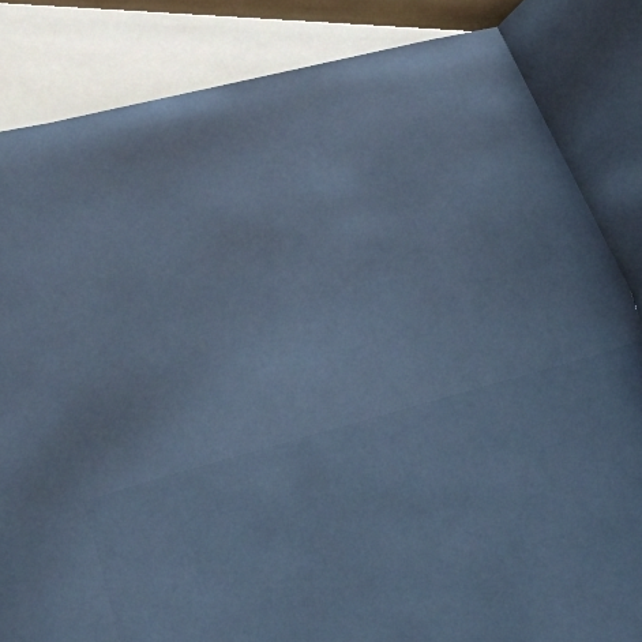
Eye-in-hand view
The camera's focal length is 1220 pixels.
1. What's the range from the camera to pixel [213, 415] (centimeters)? A rough figure will do.
9cm
2. Check whether the distance from the camera to pixel [466, 7] is below 30cm. Yes or no?
yes
3. Does pixel [480, 618] appear closer to the camera than pixel [475, 68] in this picture? Yes or no?
yes
4. What's the range from the camera to pixel [218, 85] (centimeters)? A rough figure will do.
12cm
5. What's the distance from my viewpoint to pixel [115, 179] (centimeters)? A rough figure will do.
11cm
6. distance camera pixel [434, 104]
In centimeters, please. A rough figure will do.
11cm
7. What distance separates pixel [115, 179] from pixel [475, 68] (centimeters)? A rough figure will do.
4cm
